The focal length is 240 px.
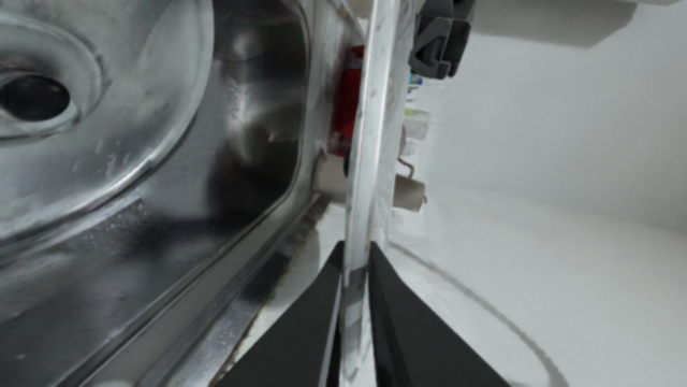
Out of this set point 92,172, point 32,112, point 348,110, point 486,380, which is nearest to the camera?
point 486,380

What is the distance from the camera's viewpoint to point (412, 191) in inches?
23.80

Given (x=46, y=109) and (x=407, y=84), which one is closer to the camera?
(x=46, y=109)

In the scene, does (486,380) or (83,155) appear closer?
(486,380)

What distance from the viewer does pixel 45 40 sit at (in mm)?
143

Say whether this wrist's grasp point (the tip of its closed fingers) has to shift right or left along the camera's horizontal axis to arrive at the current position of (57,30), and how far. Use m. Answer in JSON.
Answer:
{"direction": "left", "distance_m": 0.174}

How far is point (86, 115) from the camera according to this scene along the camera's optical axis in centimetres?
18.4

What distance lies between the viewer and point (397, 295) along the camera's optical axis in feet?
0.219

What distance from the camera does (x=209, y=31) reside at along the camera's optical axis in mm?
238

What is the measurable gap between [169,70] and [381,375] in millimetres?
290

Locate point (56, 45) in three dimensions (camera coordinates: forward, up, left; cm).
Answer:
(14.8, 9.1, 17.6)

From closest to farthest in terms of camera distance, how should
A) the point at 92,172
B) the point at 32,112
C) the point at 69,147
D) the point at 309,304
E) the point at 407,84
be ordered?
the point at 309,304 < the point at 32,112 < the point at 69,147 < the point at 92,172 < the point at 407,84

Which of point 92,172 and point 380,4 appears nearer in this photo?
point 380,4

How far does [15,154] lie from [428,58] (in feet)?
1.298

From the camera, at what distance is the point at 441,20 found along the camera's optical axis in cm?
29.2

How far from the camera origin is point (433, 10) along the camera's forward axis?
0.322 meters

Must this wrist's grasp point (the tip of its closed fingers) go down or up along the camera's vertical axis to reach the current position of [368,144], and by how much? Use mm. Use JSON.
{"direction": "up", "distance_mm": 42}

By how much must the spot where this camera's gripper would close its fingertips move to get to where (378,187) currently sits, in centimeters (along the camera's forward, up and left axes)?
(20.7, 3.4, -4.0)

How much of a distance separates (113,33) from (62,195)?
5.96 inches

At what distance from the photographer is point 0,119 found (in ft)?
0.484

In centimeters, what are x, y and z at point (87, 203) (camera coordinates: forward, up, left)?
(24.6, -1.0, 26.1)

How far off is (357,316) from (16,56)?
0.233m

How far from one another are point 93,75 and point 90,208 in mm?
148

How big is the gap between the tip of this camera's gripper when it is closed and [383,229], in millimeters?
230

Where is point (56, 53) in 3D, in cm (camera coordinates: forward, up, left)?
(15.0, 8.7, 17.9)

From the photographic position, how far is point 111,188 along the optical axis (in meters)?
0.260

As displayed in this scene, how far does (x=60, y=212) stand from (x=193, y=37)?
0.208 metres
